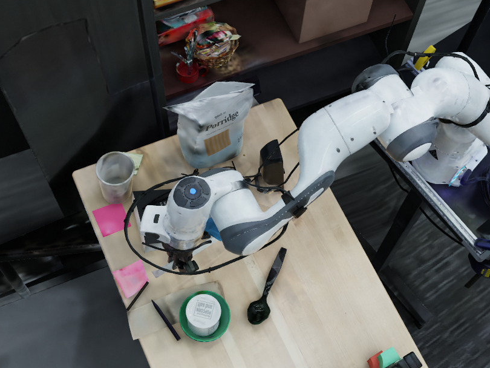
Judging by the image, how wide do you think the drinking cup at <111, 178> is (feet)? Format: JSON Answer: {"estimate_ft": 0.3}
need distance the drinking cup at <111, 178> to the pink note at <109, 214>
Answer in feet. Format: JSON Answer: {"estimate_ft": 0.3}
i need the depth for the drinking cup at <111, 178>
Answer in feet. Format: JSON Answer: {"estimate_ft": 6.2}
